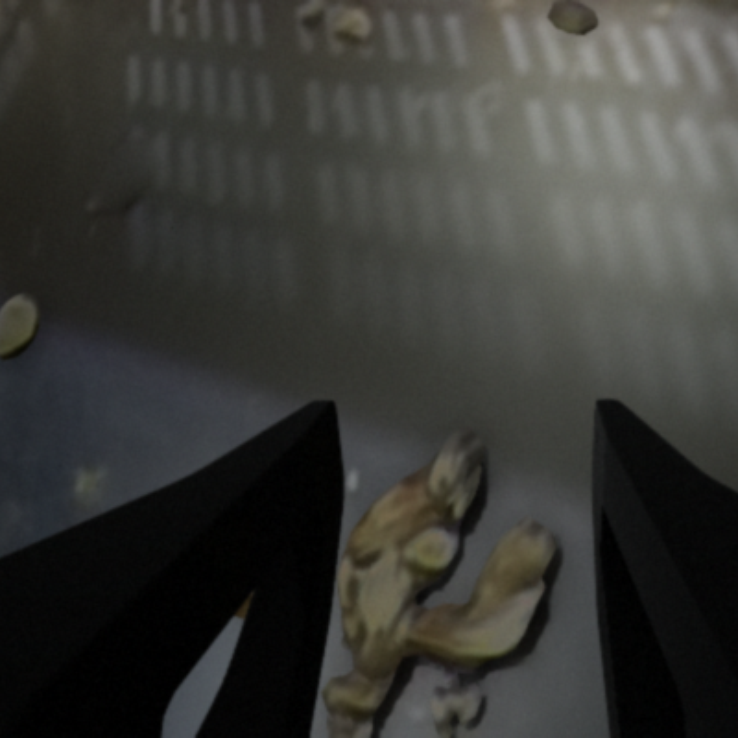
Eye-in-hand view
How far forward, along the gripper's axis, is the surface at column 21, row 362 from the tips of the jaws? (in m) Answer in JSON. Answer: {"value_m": 0.195}
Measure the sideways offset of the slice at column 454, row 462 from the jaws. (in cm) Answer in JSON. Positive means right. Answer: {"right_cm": -1.1}
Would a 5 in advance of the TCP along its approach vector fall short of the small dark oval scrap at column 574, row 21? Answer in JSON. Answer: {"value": true}
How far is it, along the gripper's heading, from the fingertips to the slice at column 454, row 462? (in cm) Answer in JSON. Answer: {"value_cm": 11.4}
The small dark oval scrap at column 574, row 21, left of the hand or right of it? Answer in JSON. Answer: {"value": "right"}
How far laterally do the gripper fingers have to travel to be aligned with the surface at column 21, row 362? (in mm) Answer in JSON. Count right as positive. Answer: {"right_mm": -160}
